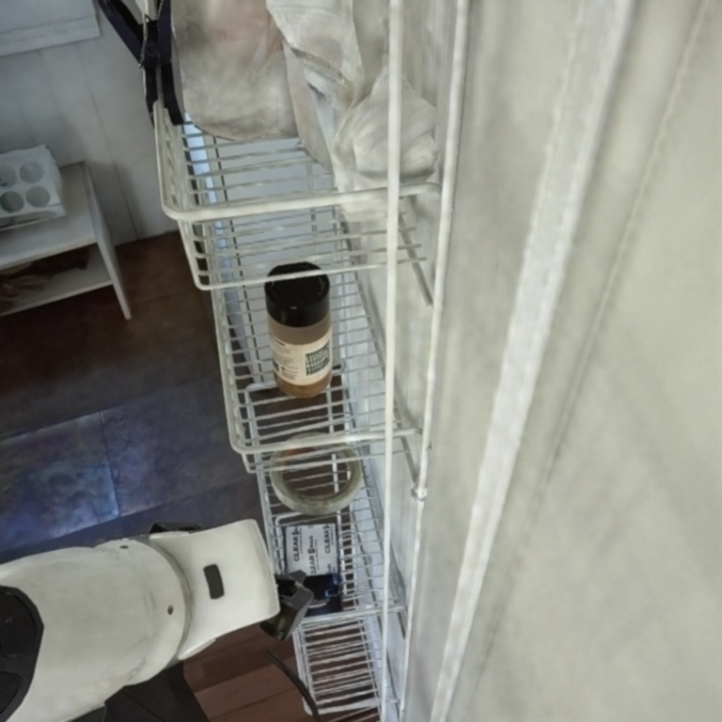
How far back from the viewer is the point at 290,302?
50.8 cm

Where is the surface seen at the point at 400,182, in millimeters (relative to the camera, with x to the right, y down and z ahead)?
(18, -80, 352)

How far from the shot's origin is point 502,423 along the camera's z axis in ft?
1.092

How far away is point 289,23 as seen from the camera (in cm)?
36.3

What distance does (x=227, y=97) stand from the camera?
1.515 feet

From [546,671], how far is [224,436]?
154.7cm

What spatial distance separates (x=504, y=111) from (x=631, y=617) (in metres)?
0.163

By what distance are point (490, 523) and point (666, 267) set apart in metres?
0.242

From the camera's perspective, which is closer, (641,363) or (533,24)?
(641,363)

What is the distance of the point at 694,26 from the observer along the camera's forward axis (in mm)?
158

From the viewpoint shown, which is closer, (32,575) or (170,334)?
(32,575)

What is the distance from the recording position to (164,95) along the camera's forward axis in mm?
382

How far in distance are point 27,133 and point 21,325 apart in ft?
1.594

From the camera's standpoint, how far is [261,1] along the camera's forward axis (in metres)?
0.433

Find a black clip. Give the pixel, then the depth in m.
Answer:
(156, 39), 0.389 m

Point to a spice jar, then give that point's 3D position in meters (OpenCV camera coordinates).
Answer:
[294,353], at (-0.046, -0.006, 0.541)

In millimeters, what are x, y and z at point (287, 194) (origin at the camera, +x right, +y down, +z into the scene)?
(-41, -92, 432)

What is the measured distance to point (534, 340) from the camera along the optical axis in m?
0.282

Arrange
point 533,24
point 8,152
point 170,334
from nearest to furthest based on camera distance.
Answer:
point 533,24 < point 8,152 < point 170,334
